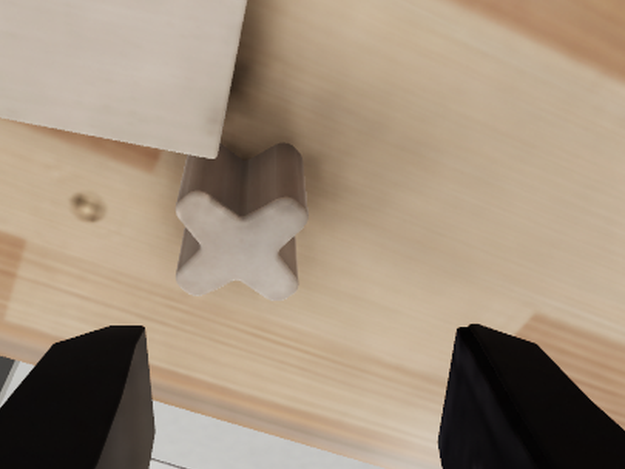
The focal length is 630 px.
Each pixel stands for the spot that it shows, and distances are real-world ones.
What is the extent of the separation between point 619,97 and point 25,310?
150 mm

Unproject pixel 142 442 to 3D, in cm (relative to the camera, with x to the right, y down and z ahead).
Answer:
(-2.4, 2.9, 8.6)

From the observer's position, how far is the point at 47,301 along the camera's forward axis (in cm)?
16.0

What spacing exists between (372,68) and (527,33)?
1.19 inches

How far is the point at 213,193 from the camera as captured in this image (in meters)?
0.120

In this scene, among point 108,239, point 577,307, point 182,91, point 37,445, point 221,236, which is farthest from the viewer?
point 577,307

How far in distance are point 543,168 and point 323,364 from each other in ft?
0.254

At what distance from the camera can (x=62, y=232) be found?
0.487 feet

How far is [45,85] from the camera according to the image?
0.327ft

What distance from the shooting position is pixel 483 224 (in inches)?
6.10

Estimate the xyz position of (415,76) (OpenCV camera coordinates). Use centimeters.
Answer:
(2.1, -3.2, 13.3)

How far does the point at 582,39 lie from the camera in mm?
131

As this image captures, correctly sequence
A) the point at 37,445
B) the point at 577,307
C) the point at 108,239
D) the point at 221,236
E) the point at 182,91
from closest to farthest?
the point at 37,445 → the point at 182,91 → the point at 221,236 → the point at 108,239 → the point at 577,307

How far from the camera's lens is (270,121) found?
136mm

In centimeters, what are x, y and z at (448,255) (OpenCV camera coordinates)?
(3.3, 0.5, 16.0)

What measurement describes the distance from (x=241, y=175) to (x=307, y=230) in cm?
2.6

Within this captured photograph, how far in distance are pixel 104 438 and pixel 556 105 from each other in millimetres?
115

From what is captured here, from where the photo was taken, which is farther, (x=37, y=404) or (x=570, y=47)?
(x=570, y=47)

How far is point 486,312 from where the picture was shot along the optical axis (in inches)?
6.73

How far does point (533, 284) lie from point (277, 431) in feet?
0.285

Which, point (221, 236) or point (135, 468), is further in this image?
point (221, 236)

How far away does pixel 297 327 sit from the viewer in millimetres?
170

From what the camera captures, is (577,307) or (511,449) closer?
(511,449)
